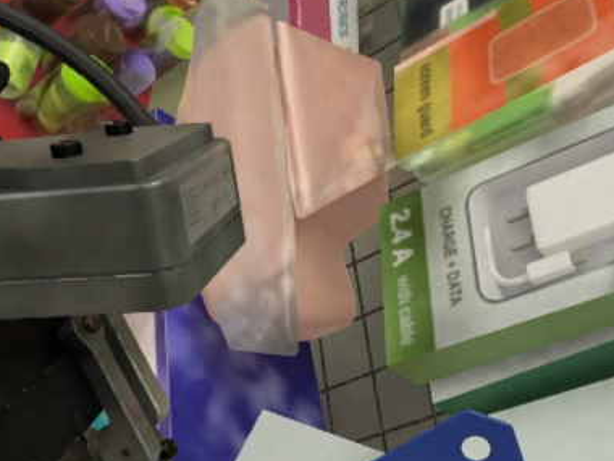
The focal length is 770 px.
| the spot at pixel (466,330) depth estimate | 322 millimeters |
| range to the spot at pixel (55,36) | 196 millimeters |
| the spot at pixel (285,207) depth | 444 millimeters |
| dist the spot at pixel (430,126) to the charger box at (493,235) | 126 millimeters |
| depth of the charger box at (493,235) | 335 millimeters |
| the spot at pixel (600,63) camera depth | 384 millimeters |
